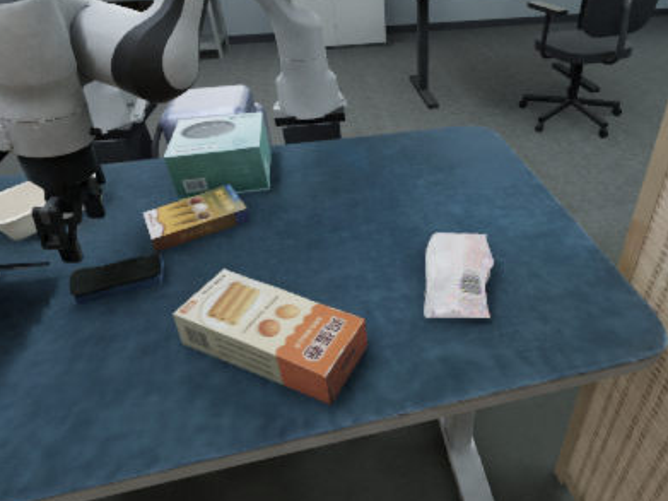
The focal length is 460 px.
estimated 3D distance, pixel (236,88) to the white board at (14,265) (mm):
773
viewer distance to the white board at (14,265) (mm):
704
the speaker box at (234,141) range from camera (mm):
885
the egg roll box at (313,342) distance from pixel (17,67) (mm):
415
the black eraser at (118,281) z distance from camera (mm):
734
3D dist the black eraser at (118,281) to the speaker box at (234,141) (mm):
312
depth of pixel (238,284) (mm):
643
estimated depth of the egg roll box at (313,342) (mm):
550
